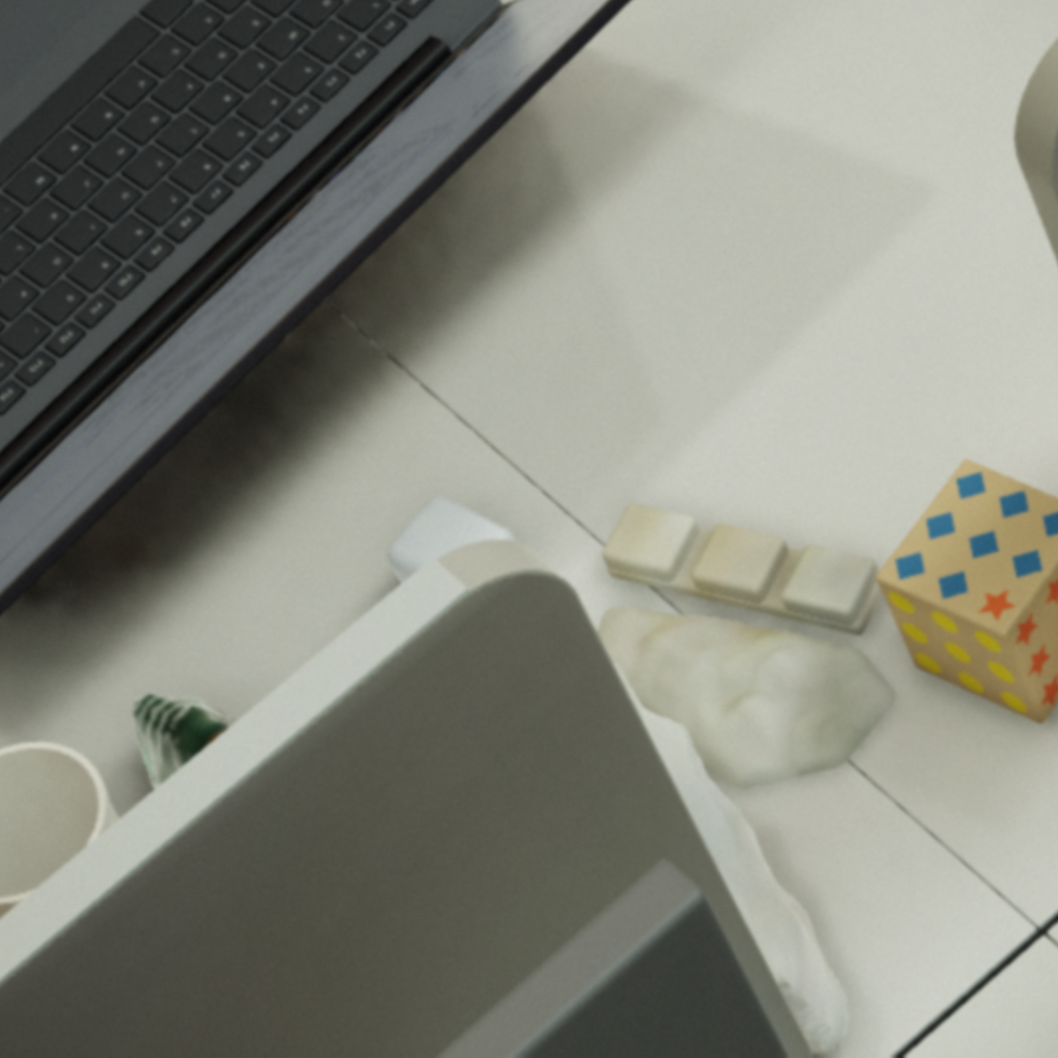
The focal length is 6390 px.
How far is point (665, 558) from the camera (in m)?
2.284
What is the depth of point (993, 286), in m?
2.334
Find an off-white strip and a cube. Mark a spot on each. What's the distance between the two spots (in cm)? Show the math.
Off-white strip: at (824, 602), depth ≈ 225.2 cm
Cube: at (975, 560), depth ≈ 219.0 cm
Gap across the image ≈ 5.2 cm
Depth gap = 225.2 - 219.0 = 6.2 cm
Distance = √(gap across the image² + depth gap²) = √(5.2² + 6.2²) = 8.1 cm
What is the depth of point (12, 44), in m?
2.537
